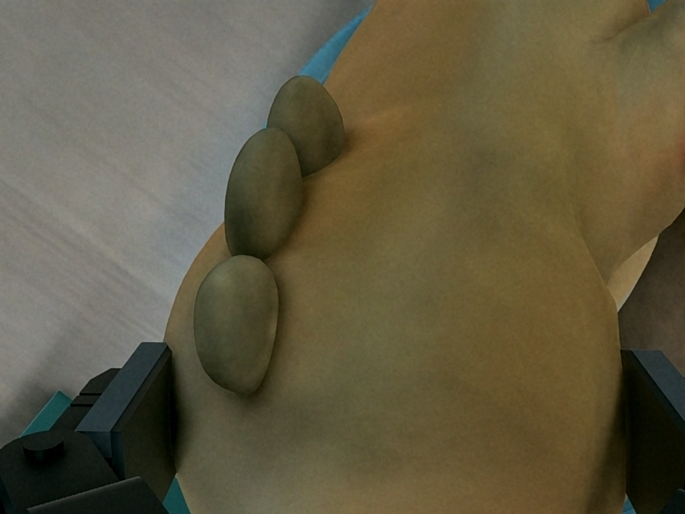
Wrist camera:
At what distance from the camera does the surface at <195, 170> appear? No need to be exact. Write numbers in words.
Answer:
forty centimetres
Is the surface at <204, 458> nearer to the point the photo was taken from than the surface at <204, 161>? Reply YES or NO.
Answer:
YES
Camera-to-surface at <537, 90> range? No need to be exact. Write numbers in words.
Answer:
fifteen centimetres
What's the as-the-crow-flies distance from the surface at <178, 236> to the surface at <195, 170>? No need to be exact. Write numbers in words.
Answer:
three centimetres
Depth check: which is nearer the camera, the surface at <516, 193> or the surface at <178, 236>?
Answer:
the surface at <516, 193>
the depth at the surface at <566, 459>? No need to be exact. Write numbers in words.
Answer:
twelve centimetres
